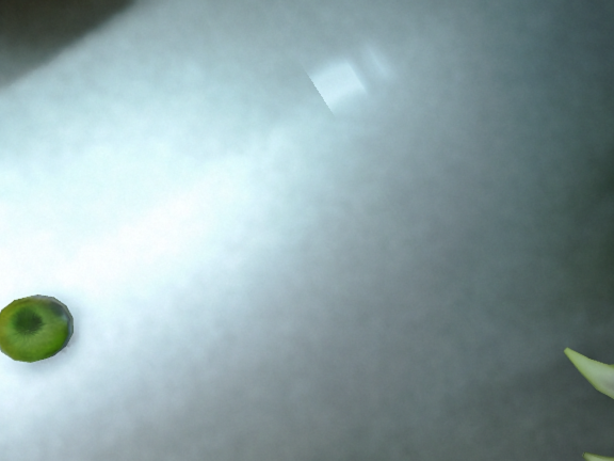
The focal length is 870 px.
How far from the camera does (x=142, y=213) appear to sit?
205 mm

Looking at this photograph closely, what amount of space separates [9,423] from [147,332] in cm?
3.7

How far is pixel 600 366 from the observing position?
15.4 cm

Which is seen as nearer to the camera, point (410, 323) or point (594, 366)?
point (594, 366)

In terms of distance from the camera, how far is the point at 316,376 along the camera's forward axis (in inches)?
8.12

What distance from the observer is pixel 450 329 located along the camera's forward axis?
209 millimetres

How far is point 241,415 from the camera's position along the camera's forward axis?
205 mm

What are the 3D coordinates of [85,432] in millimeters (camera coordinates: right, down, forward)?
(-50, 46, 202)

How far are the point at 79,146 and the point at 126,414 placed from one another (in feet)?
0.205

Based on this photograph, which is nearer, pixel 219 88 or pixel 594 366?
pixel 594 366

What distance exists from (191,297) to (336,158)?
4.7cm

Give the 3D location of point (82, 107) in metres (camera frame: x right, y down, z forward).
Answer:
(-0.052, -0.028, 0.205)

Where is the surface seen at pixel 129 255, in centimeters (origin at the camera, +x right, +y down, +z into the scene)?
(-4.1, 0.6, 20.4)

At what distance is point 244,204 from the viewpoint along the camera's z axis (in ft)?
0.678

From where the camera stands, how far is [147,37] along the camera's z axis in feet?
0.678

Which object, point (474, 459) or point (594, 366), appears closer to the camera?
point (594, 366)

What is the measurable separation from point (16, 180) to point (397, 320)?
0.094 metres

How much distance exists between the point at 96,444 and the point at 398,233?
8.5 cm

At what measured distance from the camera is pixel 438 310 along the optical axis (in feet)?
0.686

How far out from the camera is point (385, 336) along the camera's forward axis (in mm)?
208
